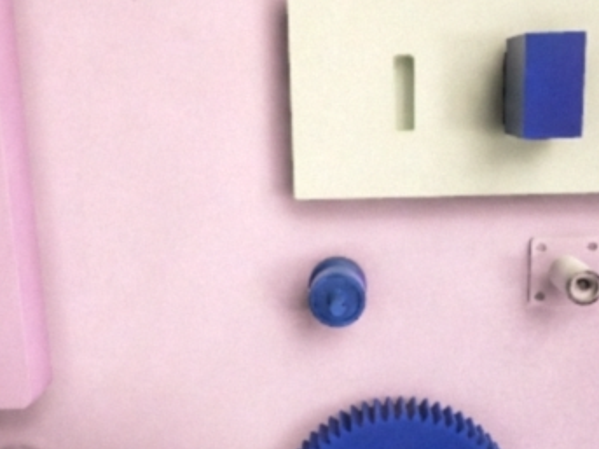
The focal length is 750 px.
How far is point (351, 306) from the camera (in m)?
0.17
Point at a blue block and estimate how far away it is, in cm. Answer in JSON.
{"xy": [559, 112], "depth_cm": 15.2}
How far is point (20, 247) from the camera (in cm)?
17.6
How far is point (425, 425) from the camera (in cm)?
18.4
